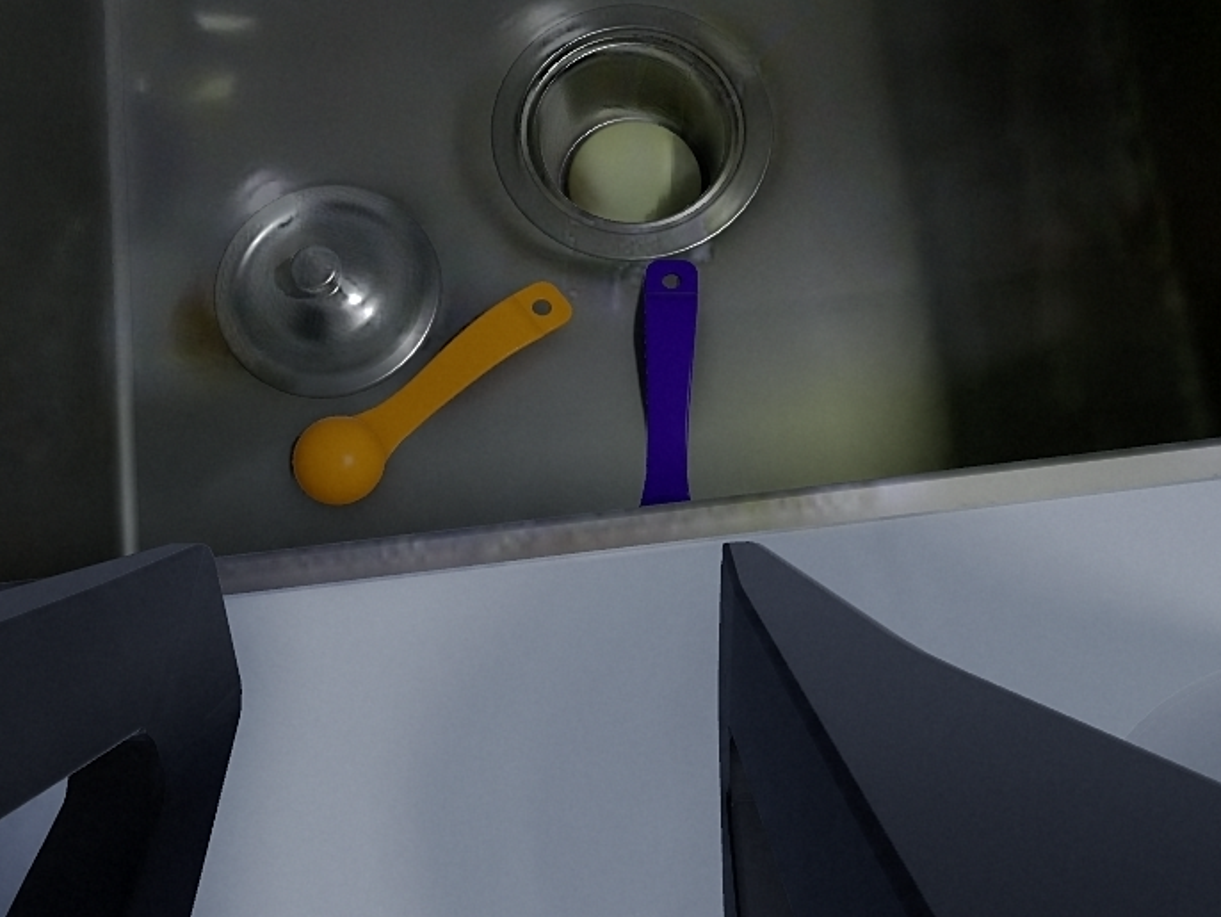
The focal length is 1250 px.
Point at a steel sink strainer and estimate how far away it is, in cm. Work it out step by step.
Location: (299, 310)
Endpoints: (247, 371), (407, 211)
Size in pixels = sqrt((407 - 247)**2 + (371 - 211)**2) = 226 px
True size ~ 7.8 cm
Distance = focal length * true size / size in pixels = 1250 * 7.8 / 226 = 43.1 cm
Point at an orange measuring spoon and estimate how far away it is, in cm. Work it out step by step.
Location: (353, 460)
Endpoints: (300, 485), (569, 306)
Size in pixels = sqrt((569 - 300)**2 + (485 - 306)**2) = 323 px
True size ~ 10.8 cm
Distance = focal length * true size / size in pixels = 1250 * 10.8 / 323 = 41.8 cm
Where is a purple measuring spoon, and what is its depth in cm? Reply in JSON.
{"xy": [666, 374], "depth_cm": 42.1}
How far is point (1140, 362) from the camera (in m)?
0.431
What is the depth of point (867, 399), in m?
0.427
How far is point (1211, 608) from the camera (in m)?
0.196
